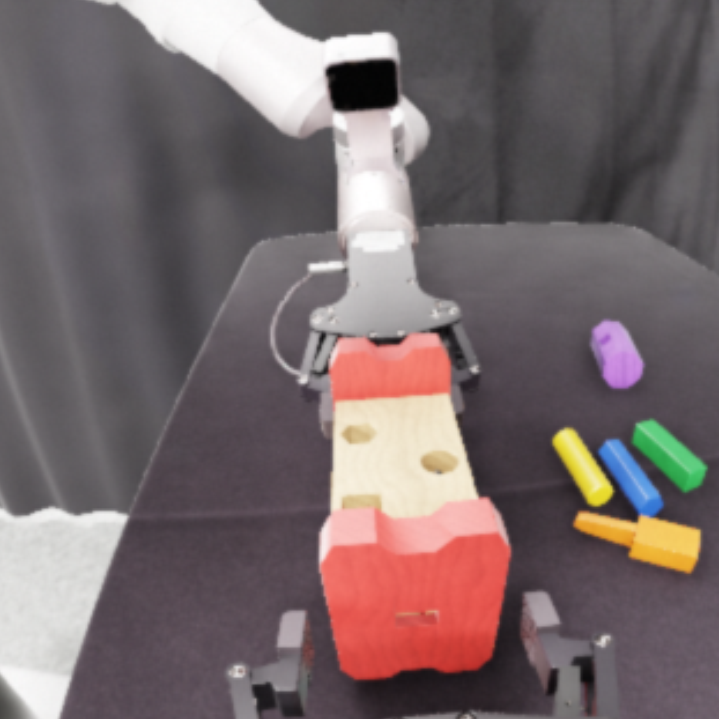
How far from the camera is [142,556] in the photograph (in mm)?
263

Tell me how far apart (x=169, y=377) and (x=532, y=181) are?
32.50 inches

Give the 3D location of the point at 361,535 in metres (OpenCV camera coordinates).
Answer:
(0.000, 0.053, 0.160)

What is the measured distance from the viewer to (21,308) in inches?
41.87

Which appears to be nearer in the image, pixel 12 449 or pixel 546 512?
pixel 546 512

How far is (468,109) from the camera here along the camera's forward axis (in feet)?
2.932

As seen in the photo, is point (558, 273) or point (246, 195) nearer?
point (558, 273)

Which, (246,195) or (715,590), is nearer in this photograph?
(715,590)

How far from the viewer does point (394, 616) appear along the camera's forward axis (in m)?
0.174

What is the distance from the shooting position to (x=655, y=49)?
2.424ft

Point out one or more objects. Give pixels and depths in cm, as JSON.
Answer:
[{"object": "square peg", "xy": [685, 468], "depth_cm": 26.8}, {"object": "red notched block", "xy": [366, 613], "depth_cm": 17.3}, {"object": "round peg", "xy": [602, 488], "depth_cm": 26.4}]

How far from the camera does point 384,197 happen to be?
37.1cm

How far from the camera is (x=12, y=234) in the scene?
99.9 cm

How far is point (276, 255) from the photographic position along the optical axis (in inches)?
28.19

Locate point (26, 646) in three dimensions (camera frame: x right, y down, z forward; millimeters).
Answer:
(-753, 626, 953)

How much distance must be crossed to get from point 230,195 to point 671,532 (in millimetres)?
923

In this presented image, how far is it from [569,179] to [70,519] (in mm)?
1467

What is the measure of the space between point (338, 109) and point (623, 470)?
262 millimetres
